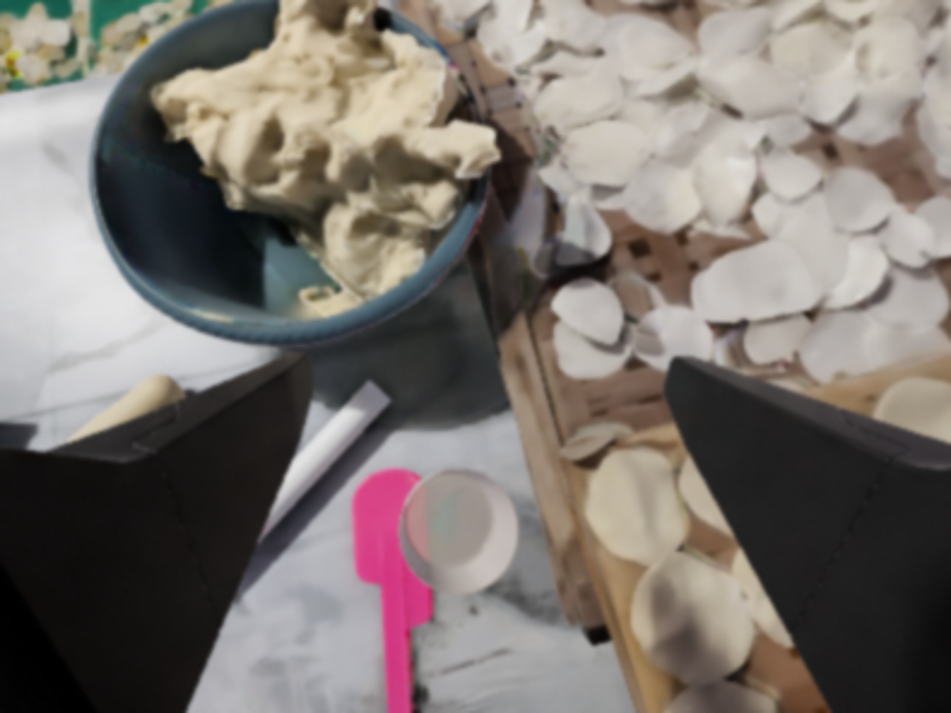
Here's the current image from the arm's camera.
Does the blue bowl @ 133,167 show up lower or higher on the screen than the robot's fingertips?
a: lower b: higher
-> b: higher
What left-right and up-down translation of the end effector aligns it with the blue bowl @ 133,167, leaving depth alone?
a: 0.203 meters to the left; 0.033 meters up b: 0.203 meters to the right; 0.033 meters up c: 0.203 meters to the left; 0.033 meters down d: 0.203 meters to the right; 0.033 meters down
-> a: 0.203 meters to the left; 0.033 meters up
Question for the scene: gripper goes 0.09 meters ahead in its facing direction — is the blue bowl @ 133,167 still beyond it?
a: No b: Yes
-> b: Yes
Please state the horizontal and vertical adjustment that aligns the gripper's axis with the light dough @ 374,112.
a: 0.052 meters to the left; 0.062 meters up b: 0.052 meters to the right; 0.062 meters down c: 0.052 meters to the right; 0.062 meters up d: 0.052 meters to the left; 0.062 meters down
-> a: 0.052 meters to the left; 0.062 meters up
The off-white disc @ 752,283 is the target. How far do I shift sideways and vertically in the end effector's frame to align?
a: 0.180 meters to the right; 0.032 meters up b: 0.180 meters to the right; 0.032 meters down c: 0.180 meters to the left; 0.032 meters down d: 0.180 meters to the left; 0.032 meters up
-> b: 0.180 meters to the right; 0.032 meters down
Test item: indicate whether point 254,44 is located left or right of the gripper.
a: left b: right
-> a: left
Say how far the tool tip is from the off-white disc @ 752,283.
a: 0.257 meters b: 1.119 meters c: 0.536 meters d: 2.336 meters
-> a: 0.257 meters
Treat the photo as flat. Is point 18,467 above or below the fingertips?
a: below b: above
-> a: below
